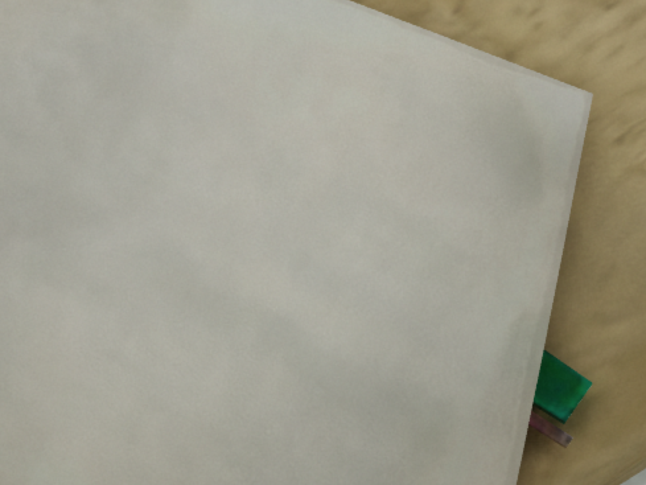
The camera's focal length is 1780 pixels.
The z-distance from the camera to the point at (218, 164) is 38 centimetres.
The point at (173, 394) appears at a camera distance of 35 centimetres.
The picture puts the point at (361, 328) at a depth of 36 centimetres.
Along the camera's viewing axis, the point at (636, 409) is 37 centimetres out.
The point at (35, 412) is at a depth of 35 centimetres.
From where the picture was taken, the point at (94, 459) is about 34 centimetres away.
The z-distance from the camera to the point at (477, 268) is 37 centimetres.
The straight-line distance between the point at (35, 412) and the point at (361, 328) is 7 centimetres.
